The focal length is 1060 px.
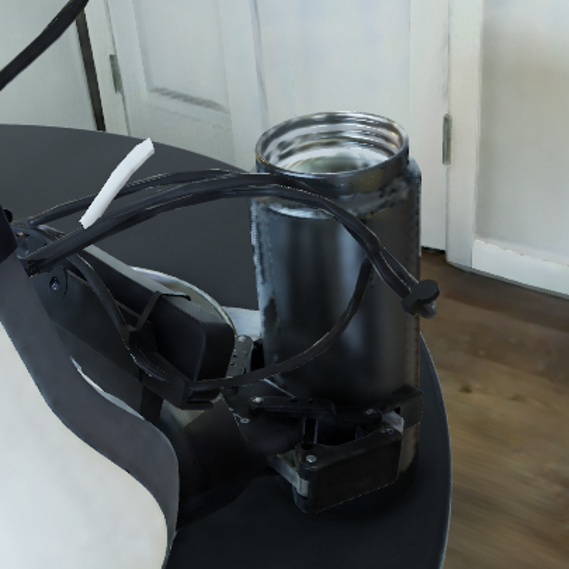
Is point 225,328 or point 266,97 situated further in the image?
point 266,97

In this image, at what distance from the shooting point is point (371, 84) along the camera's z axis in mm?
2214

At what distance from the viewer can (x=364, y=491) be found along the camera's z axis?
516 millimetres

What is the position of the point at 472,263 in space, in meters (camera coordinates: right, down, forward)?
(0.396, -0.042, 2.259)

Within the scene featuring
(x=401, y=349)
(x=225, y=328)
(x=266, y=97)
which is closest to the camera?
(x=225, y=328)

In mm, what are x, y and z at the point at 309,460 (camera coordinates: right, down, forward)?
(12, 83, 495)

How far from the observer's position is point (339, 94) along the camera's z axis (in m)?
2.275

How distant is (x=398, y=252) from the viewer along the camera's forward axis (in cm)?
51.6

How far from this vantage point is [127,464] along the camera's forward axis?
315mm

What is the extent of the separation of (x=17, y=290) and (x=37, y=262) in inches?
4.15

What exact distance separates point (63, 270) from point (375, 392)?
0.175 metres

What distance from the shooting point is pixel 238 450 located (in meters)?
0.500

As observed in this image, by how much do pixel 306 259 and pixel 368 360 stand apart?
0.067 meters

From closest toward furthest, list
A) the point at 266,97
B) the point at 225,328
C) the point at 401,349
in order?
1. the point at 225,328
2. the point at 401,349
3. the point at 266,97

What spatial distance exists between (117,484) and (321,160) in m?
0.293

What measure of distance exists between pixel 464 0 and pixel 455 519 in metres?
0.953

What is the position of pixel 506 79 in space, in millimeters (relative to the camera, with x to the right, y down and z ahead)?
(414, -381, 2039)

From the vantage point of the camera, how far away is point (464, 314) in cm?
211.9

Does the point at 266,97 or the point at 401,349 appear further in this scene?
the point at 266,97

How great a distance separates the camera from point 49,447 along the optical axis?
0.960 feet

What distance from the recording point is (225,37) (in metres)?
2.361

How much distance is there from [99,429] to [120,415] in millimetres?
12
